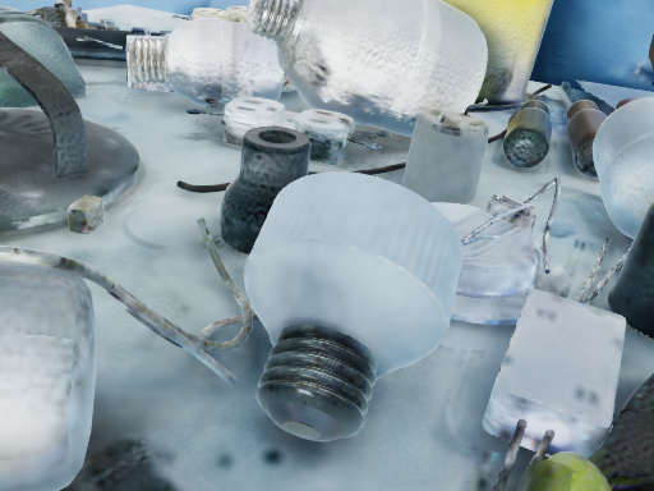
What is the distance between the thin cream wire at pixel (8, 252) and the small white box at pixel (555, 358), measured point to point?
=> 135mm.
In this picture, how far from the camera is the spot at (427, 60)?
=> 322mm.
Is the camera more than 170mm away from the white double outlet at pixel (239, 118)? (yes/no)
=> Yes.
